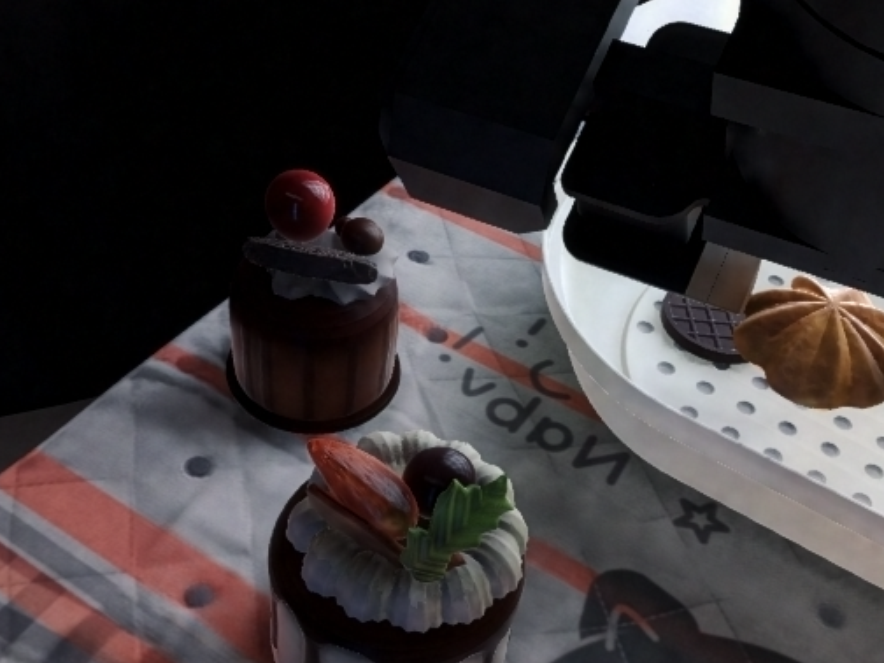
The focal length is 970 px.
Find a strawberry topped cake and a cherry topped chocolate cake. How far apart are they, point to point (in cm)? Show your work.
Strawberry topped cake: pixel (390, 656), depth ≈ 22.6 cm
Cherry topped chocolate cake: pixel (318, 349), depth ≈ 30.3 cm
Difference in the image plane ≈ 7.7 cm
Depth difference = 30.3 − 22.6 = 7.7 cm
Distance = √(difference in the image plane² + depth difference²) = √(7.7² + 7.7²) = 10.9 cm
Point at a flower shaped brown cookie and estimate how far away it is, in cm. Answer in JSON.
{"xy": [860, 353], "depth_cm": 23.8}
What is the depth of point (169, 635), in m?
0.269
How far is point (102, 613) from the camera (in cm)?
27.2
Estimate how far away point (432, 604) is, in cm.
22.5
